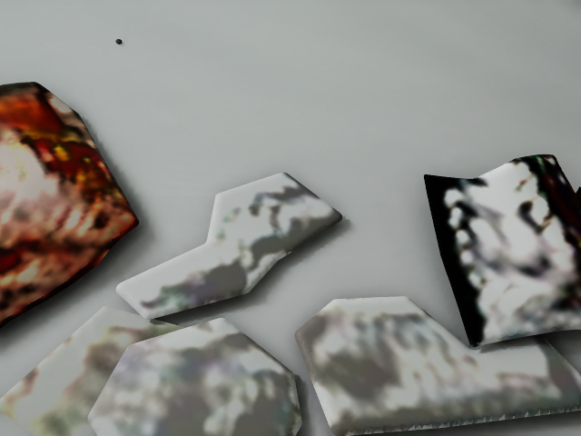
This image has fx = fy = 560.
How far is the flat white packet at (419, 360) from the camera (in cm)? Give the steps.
Real span ≈ 12.5 cm
Edges: (307, 370), (554, 349)
Span in the image = √((554 - 307)² + (370 - 349)²) = 248 px
Distance from the camera = focal length × real span / span in the image = 560 × 12.5 / 248 = 28.2 cm
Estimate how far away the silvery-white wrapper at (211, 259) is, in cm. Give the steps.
Real span ≈ 12.3 cm
Edges: (140, 314), (305, 187)
Span in the image = √((305 - 140)² + (314 - 187)²) = 208 px
Distance from the camera = focal length × real span / span in the image = 560 × 12.3 / 208 = 33.1 cm
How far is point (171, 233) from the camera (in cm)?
33.2
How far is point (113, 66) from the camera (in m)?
0.424
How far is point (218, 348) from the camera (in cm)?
28.1
